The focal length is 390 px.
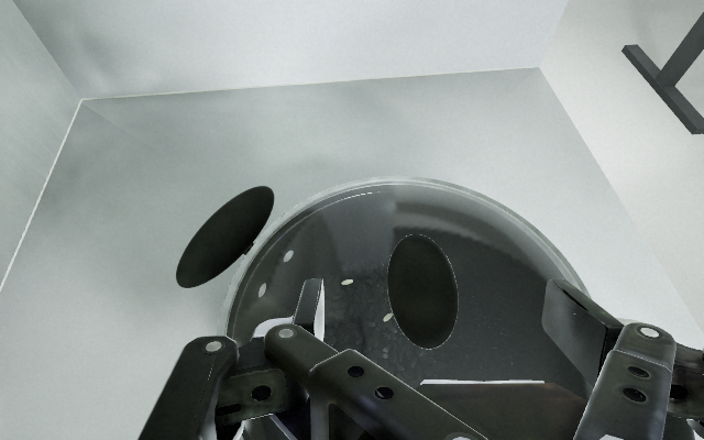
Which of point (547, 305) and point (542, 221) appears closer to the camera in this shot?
point (547, 305)

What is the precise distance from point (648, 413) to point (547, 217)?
1.233ft

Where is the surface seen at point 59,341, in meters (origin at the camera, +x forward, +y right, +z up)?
(0.346, -0.256, -0.106)

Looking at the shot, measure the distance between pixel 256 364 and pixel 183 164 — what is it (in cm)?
41.1

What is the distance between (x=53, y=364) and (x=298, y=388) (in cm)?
33.6

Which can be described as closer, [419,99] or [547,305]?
[547,305]

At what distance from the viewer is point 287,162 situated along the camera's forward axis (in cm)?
46.3

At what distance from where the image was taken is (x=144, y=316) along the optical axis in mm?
358

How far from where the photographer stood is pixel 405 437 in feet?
0.229

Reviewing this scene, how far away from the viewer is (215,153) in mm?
472

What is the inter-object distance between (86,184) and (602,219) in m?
0.565

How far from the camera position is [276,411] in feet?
0.356

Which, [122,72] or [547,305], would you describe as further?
[122,72]

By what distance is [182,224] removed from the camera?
414mm

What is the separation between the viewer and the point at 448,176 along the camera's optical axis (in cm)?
44.9

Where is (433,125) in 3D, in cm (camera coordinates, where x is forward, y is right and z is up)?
(49.6, 10.3, 11.8)

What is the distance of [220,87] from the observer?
0.537 metres
